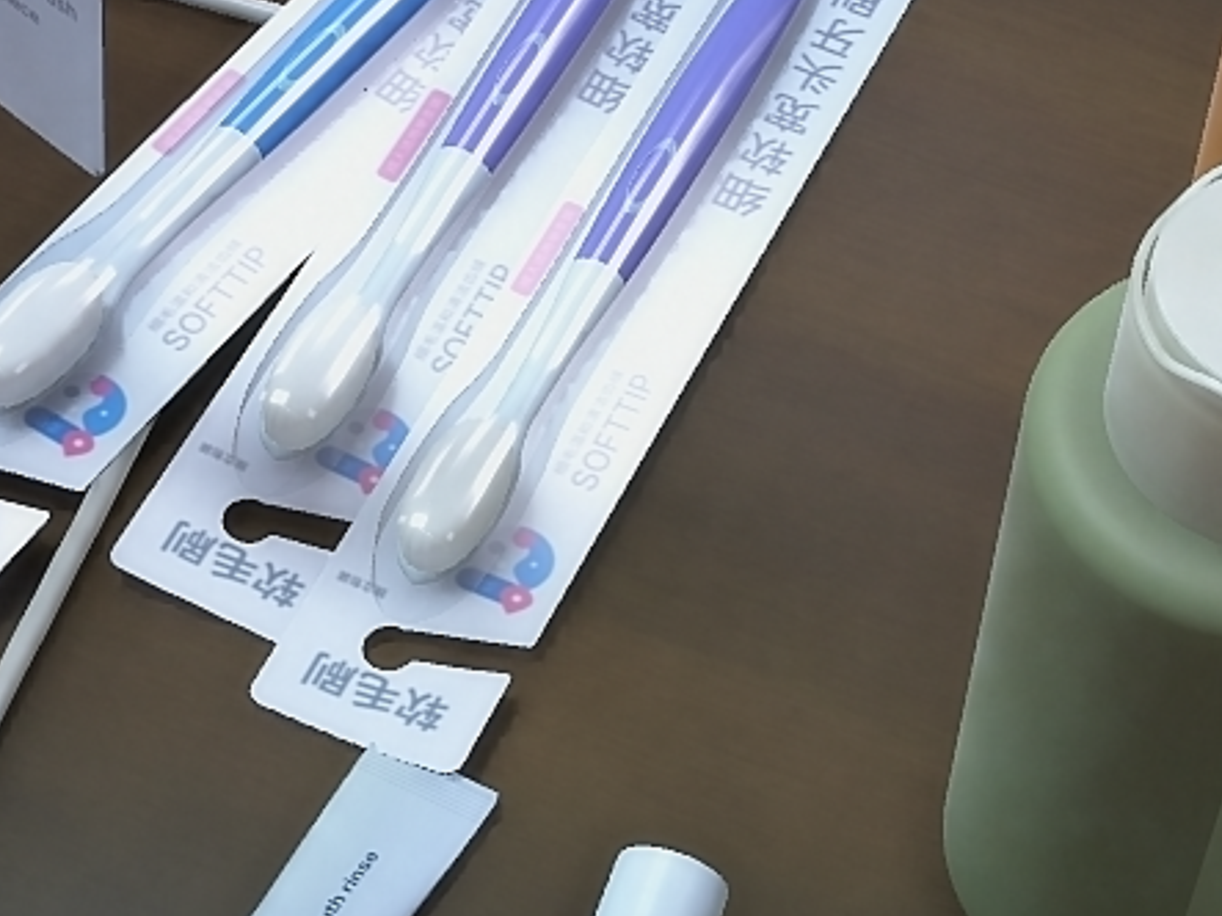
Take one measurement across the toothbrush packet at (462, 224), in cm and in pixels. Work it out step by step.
Real span ≈ 3.5 cm
Opposite edges: (372, 163), (516, 261)
Apparent span = √((516 - 372)² + (261 - 163)²) = 174 px
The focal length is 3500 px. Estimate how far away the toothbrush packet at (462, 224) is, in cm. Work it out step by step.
Depth = focal length × real span / apparent span = 3500 × 3.5 / 174 = 70.4 cm
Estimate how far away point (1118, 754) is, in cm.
52.4
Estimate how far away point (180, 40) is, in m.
0.710
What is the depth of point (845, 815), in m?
0.609
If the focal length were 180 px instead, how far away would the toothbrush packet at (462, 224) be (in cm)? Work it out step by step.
Depth = focal length × real span / apparent span = 180 × 3.5 / 174 = 3.6 cm
